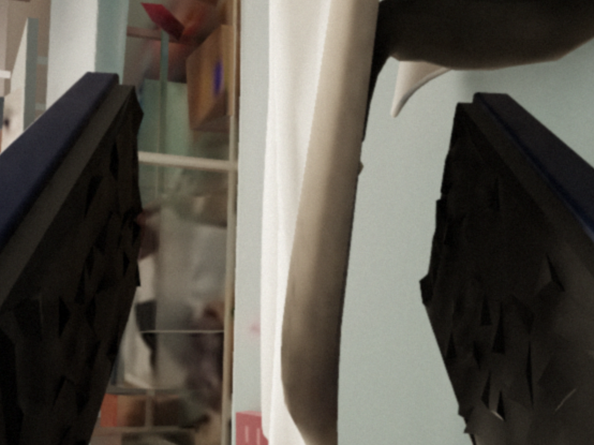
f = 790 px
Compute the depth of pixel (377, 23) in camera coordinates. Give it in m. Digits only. 0.145
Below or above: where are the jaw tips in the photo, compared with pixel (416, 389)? above
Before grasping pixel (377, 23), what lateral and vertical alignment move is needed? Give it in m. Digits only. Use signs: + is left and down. [-0.018, -0.008]
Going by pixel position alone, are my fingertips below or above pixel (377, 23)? below
